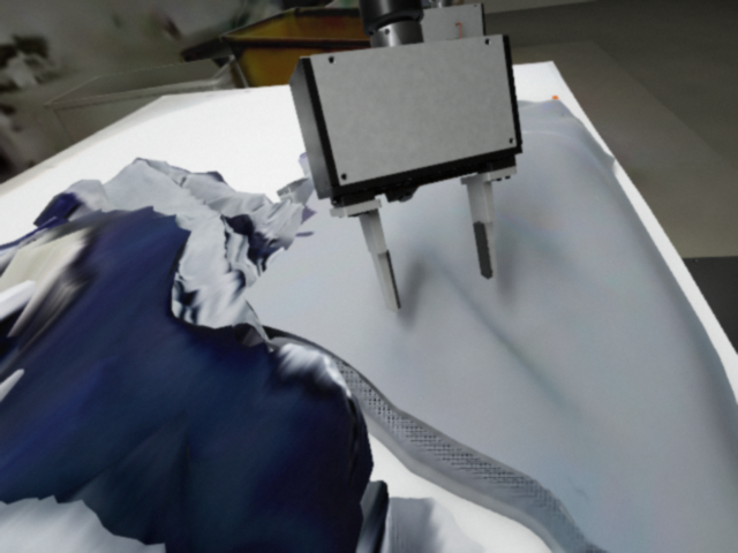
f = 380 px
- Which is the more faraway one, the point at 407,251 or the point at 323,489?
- the point at 407,251
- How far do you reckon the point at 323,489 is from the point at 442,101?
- around 262 millimetres
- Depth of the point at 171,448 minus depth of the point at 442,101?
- around -34 millimetres
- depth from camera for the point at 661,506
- around 226 millimetres
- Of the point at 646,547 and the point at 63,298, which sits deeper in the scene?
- the point at 63,298
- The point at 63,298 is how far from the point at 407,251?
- around 285 millimetres
